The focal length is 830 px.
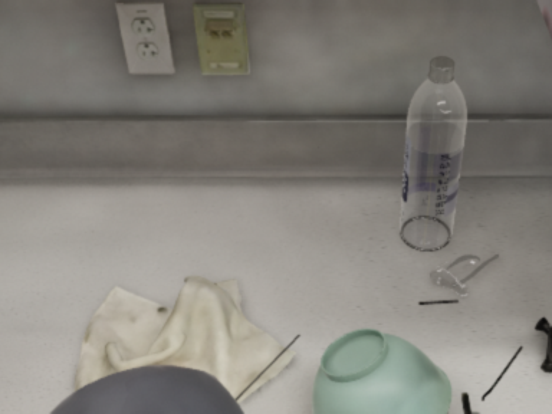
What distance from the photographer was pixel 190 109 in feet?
4.226

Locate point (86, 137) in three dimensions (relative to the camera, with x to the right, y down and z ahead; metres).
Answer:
(-0.295, -0.109, 1.312)

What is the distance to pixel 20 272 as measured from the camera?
1.198 meters

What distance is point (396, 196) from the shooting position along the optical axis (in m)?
1.285

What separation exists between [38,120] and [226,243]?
0.358 metres

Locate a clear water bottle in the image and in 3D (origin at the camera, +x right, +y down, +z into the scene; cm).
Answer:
(444, 127), at (21.3, -10.1, 104.2)

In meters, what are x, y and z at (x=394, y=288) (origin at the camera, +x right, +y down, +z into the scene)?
(0.163, 0.112, 1.140)

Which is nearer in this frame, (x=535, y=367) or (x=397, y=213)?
(x=535, y=367)

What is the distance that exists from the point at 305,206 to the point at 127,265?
0.926 ft

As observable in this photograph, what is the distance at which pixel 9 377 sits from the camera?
1059 millimetres

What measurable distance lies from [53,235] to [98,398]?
0.941 metres

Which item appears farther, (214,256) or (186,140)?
(186,140)

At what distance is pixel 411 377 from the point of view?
2.905 feet

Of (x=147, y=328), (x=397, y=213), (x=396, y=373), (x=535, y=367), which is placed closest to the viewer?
(x=396, y=373)

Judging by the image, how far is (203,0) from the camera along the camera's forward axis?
3.818ft

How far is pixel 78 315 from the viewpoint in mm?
1131

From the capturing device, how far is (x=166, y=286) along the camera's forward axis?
1.163 metres

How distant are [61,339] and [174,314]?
16.1 cm
